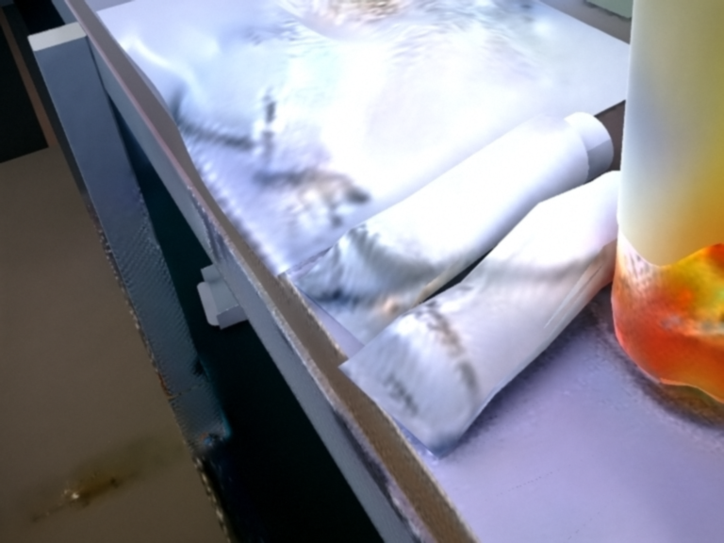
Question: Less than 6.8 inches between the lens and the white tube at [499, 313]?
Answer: Nope

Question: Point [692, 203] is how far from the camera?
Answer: The range from the camera to point [692, 203] is 7.4 inches.

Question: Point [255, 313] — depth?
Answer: Point [255, 313] sits 13.8 inches from the camera.

